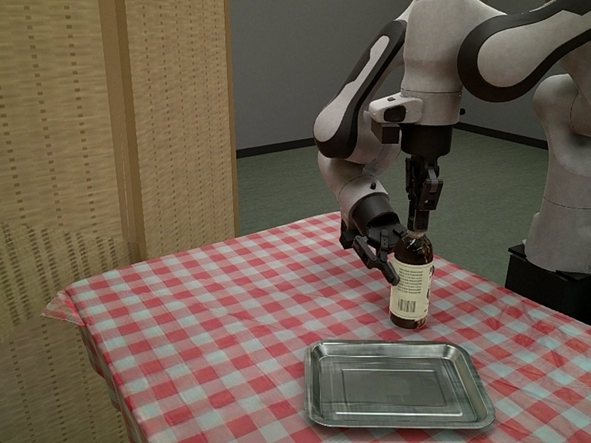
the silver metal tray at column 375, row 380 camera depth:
765mm
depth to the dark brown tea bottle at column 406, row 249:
837mm
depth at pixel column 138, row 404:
725mm
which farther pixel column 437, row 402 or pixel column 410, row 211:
pixel column 410, row 211
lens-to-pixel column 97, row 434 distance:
1307mm
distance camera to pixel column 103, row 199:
1138mm
